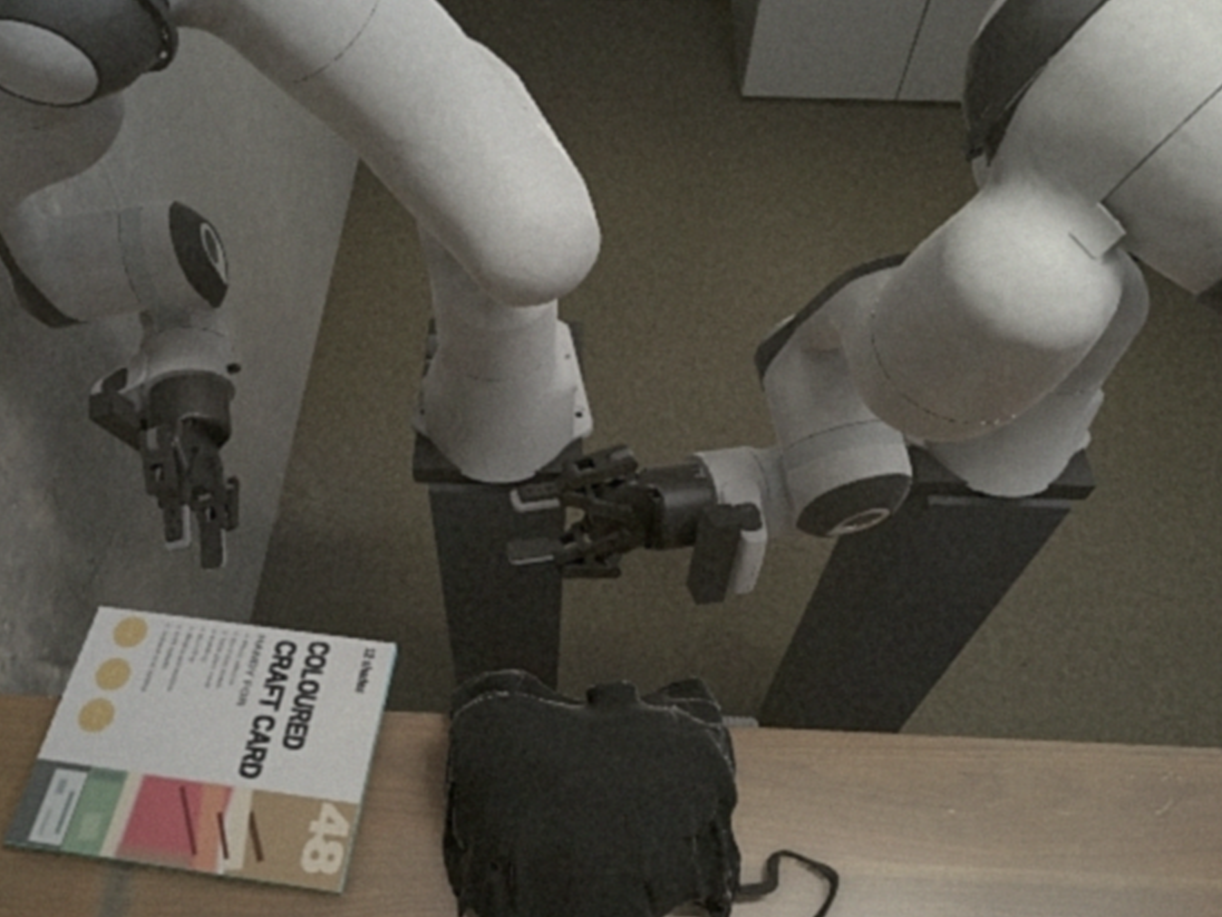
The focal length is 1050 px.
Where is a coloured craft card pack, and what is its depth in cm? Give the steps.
Location: (208, 724)
Opposite edges: (51, 722), (370, 770)
Size in pixels = √((370 − 51)² + (770 − 722)²) = 323 px
Actual size ≈ 28.2 cm
Distance from the camera = focal length × actual size / size in pixels = 1050 × 28.2 / 323 = 91.7 cm
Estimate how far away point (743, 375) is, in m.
2.268
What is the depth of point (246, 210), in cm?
181.7
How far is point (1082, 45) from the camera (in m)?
0.486
